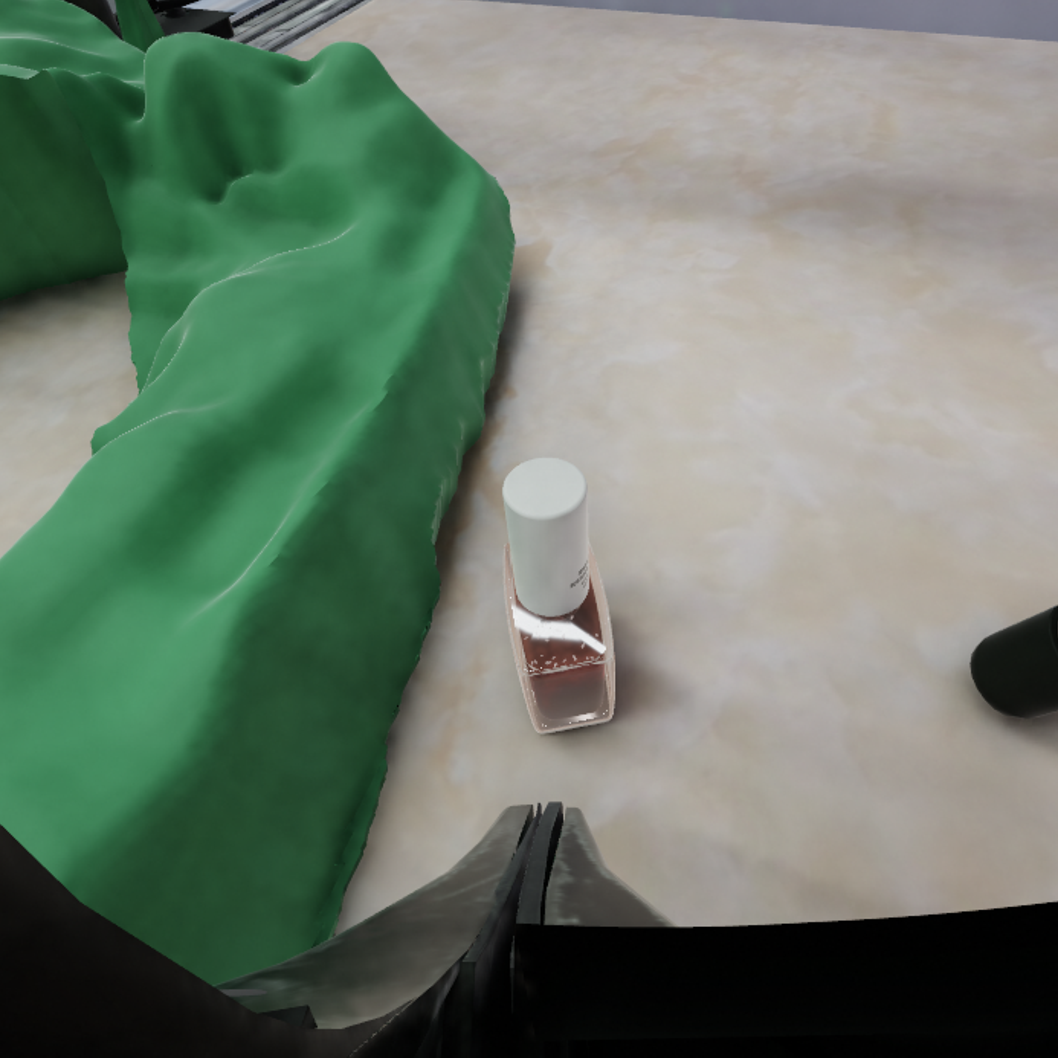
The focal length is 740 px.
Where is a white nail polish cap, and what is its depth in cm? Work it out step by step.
Position in the image: (550, 544)
Edges: (508, 538), (587, 536)
Apparent span = √((587 - 508)² + (538 - 536)²) = 79 px
Actual span ≈ 1.5 cm
Distance = focal length · actual span / apparent span = 740 · 1.5 / 79 = 14.1 cm
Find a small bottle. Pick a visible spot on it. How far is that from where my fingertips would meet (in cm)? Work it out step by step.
Where the fingertips would meet: pixel (544, 794), depth ≈ 10.9 cm
Small bottle: pixel (573, 683), depth ≈ 15.0 cm
Ahead = object depth - fingertip depth = 15.0 - 10.9 = 4.1 cm
Right of the fingertips ≈ 0.3 cm
Down from the fingertips ≈ -0.5 cm
Straight-line distance = √(ahead² + right² + down²) = √(4.1² + 0.3² + (-0.5)²) = 4.1 cm
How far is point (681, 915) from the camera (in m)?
0.144
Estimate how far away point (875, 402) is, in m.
0.242
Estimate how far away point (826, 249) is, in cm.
30.5
